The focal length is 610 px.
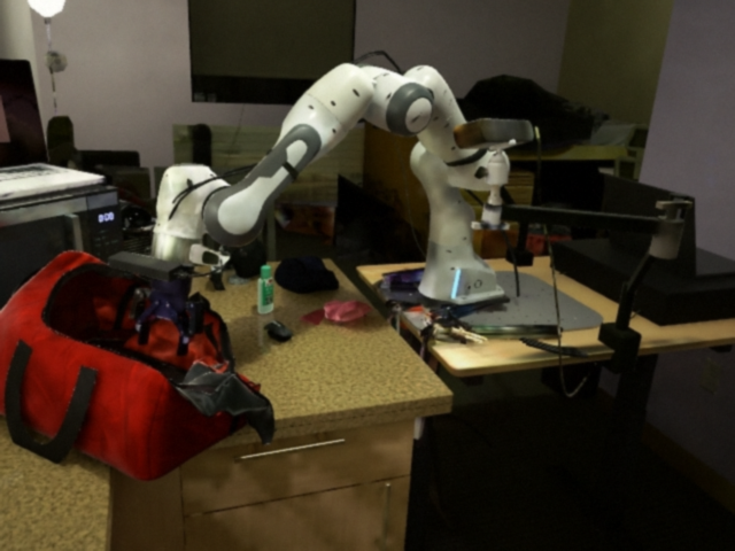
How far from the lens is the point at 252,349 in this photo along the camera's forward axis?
50.86 inches

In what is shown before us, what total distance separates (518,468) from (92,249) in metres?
1.76

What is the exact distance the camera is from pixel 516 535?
2014 millimetres

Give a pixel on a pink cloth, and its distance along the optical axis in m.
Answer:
(340,308), 1.455 m

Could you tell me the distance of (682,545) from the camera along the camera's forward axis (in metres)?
2.01

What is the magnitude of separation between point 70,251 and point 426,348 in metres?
0.77

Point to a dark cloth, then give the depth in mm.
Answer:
(302, 280), 1616 mm

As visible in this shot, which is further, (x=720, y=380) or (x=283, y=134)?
(x=720, y=380)

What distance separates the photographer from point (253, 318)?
1444 millimetres

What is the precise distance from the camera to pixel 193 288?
63.17 inches

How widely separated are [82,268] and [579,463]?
2.02 m

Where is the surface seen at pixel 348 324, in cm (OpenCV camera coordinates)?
(-4.5, 11.5, 144.2)

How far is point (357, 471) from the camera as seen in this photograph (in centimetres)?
118.1

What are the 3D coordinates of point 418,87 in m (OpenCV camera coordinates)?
(0.097, -0.357, 1.163)

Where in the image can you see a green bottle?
(263, 303)

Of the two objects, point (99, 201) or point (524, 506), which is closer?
point (99, 201)

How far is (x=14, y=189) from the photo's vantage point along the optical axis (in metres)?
1.18

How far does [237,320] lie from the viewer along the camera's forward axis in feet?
4.68

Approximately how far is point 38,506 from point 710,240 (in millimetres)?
2206

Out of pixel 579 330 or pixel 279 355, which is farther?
pixel 579 330
